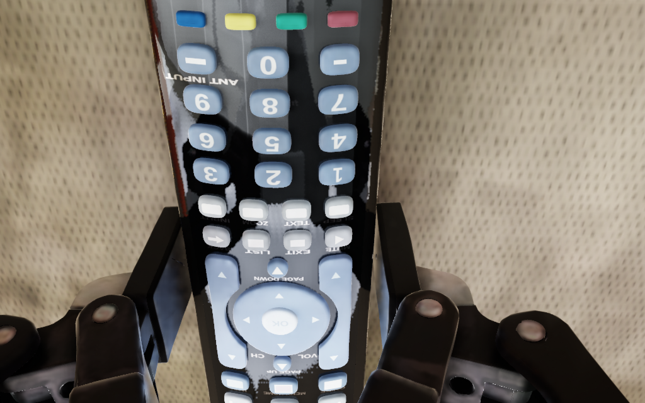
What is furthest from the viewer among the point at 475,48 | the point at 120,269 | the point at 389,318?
the point at 120,269

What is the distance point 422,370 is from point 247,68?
0.065 m

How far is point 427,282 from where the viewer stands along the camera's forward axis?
0.129 m

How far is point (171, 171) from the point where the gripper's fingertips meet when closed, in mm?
38

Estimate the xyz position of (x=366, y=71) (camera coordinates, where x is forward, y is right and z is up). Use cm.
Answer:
(11.6, 0.9, 2.6)

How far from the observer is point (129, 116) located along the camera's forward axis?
0.524 feet

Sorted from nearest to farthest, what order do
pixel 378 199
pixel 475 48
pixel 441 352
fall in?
pixel 441 352
pixel 475 48
pixel 378 199

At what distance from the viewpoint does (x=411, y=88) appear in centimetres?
15.1

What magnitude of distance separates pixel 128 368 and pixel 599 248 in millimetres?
146

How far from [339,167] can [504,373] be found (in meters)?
0.053

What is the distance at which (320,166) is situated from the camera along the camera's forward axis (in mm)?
124

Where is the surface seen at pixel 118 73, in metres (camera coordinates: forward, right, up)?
(0.153, -0.055, 0.034)

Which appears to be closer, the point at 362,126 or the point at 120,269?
the point at 362,126

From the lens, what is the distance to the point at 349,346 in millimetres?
158

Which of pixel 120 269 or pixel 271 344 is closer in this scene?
pixel 271 344

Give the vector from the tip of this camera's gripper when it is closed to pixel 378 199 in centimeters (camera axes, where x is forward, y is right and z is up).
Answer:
(1.0, 2.8, 0.7)

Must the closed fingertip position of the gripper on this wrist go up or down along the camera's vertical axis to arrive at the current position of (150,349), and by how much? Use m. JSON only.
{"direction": "down", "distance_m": 0.026}

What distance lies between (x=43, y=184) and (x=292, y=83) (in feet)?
0.338

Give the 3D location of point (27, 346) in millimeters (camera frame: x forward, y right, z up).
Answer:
(109, -56, -28)

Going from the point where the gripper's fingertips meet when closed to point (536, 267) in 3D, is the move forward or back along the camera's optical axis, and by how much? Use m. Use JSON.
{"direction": "forward", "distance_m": 0.024}

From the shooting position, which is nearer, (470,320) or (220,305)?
(470,320)

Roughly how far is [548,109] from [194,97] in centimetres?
9.5

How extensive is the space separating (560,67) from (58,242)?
16.2 cm

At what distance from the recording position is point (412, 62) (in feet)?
0.483

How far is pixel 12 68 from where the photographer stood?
0.155 m

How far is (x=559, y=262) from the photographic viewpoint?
0.604ft

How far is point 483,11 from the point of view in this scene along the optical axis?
0.140 meters
